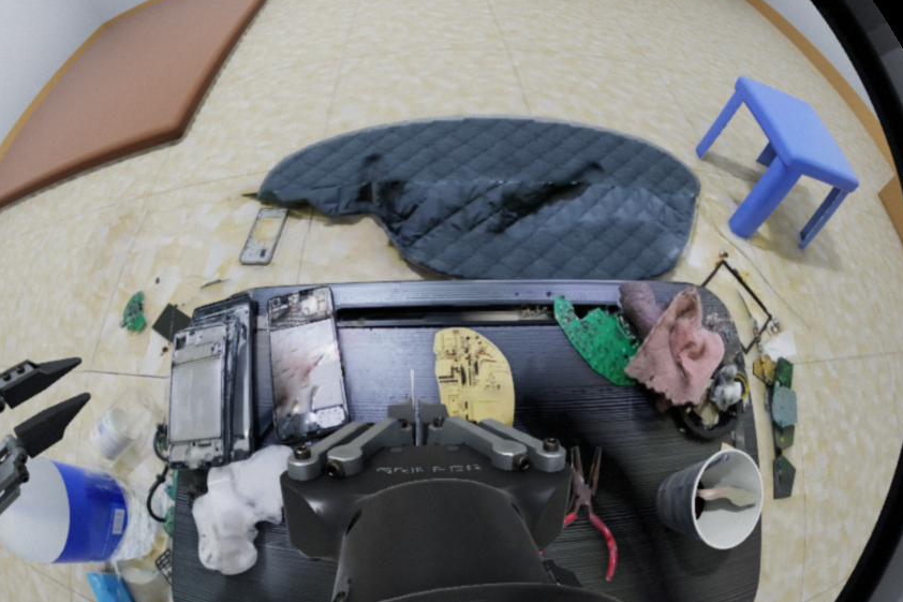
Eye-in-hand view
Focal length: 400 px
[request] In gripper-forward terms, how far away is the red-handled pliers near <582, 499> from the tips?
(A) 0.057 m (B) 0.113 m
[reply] A
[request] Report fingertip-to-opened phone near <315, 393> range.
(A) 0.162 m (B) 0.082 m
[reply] A
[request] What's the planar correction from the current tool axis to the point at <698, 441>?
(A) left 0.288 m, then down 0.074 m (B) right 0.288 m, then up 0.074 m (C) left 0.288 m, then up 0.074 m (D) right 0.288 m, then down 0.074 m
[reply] D
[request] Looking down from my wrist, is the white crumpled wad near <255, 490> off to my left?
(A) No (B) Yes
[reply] B
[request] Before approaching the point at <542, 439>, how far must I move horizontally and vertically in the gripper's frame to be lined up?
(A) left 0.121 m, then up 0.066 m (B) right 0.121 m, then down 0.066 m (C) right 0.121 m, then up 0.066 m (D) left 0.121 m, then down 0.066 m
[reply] B
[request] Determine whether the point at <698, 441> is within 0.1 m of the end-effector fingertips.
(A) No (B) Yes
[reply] A
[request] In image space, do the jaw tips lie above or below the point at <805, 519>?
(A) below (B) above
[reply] B
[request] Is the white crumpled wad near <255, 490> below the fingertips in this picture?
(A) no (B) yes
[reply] B
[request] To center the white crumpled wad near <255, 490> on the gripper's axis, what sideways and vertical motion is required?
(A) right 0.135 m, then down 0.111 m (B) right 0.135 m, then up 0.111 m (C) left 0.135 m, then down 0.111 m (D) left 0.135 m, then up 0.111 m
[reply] C
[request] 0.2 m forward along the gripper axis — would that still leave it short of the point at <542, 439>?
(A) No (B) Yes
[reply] A
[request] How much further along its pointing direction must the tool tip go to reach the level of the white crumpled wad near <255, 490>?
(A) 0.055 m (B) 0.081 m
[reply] B
